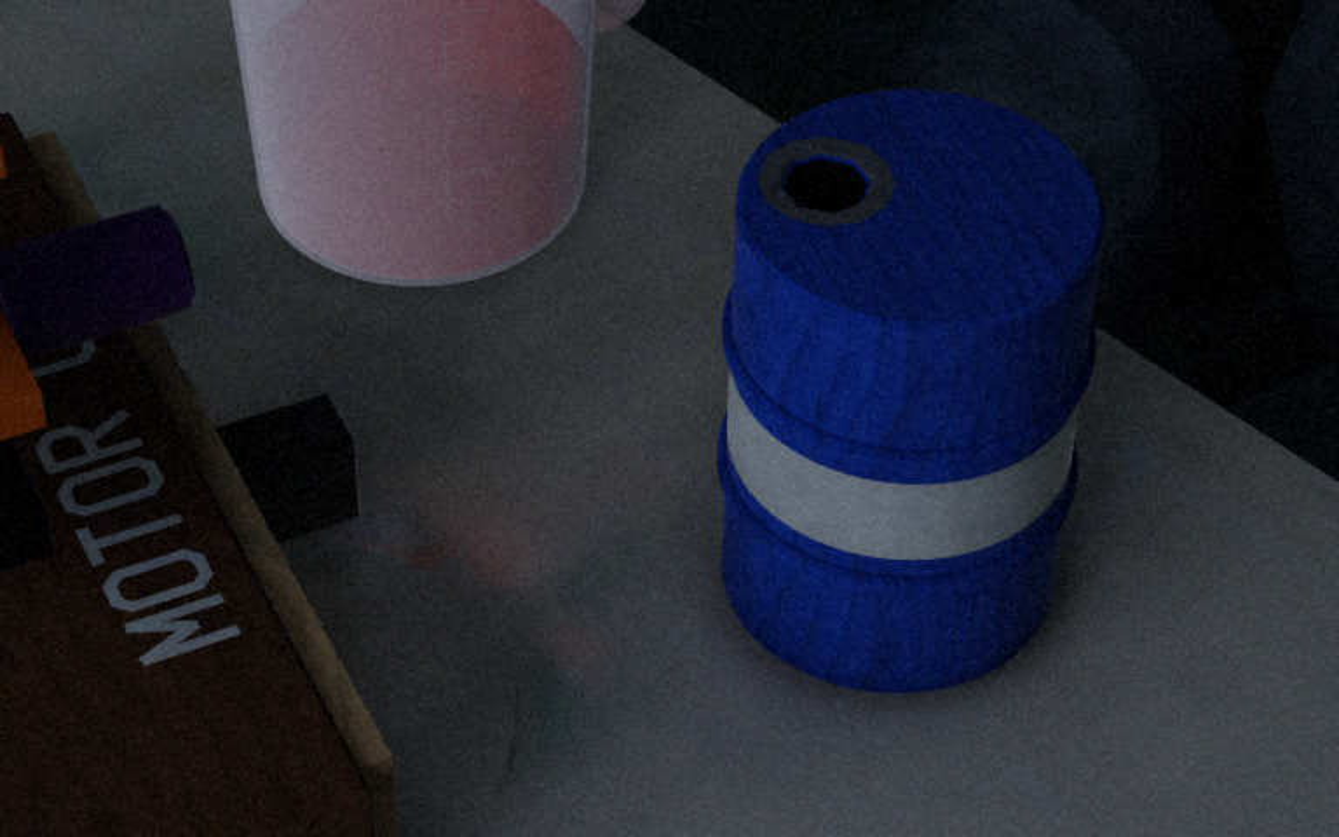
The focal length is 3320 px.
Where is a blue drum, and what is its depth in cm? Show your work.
Pixel: (958, 464)
Opposite edges: (884, 691), (926, 90)
Size in the image = √((926 − 884)² + (691 − 90)²) = 602 px
Physical size ≈ 10.4 cm
Distance = focal length × physical size / size in the image = 3320 × 10.4 / 602 = 57.4 cm
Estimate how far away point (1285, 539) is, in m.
0.61
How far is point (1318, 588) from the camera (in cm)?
60.1
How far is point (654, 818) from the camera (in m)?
0.56
